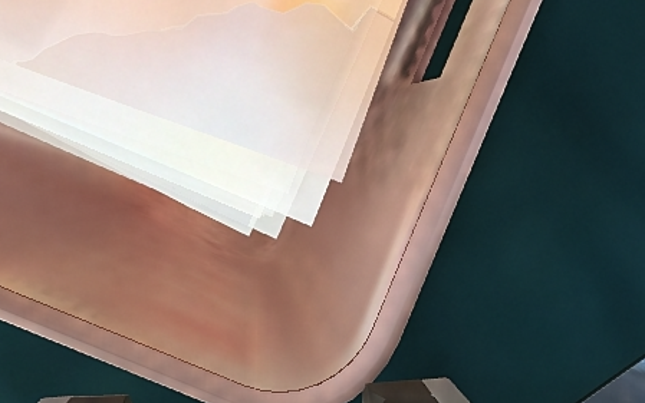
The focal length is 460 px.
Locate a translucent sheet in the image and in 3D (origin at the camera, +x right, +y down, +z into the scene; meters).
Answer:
[273,103], at (-0.006, -0.012, 0.053)

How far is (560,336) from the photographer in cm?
19.6

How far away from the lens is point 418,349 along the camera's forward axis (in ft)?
0.611

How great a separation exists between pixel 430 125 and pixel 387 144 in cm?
1.7

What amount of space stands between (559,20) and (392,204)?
13.4 cm

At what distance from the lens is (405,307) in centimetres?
8.6

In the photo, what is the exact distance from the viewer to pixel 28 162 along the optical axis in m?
0.135

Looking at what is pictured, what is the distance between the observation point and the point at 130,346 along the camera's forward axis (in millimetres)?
79

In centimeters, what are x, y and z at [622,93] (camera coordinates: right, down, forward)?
(11.0, -4.3, 19.1)

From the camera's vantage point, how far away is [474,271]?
0.615 ft

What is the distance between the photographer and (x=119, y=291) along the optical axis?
0.302 ft

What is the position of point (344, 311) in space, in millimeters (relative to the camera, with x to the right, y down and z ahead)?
(3, 22, 99)

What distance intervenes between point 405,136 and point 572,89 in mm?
116

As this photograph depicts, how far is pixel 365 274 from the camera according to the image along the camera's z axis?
0.097 metres
